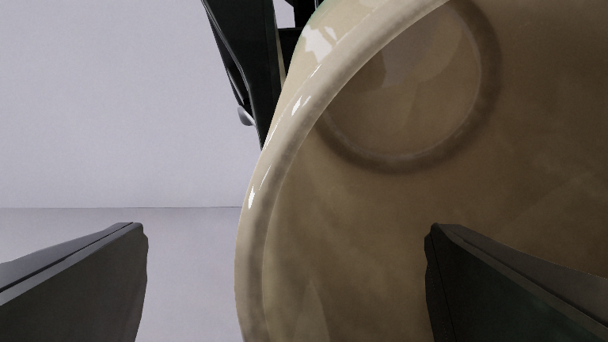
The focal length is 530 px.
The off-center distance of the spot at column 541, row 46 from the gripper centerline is seven centimetres to the right.
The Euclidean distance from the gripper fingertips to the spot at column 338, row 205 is five centimetres.
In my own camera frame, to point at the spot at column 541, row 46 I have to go up.
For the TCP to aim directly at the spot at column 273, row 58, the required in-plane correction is one centimetre to the left and five centimetres up.
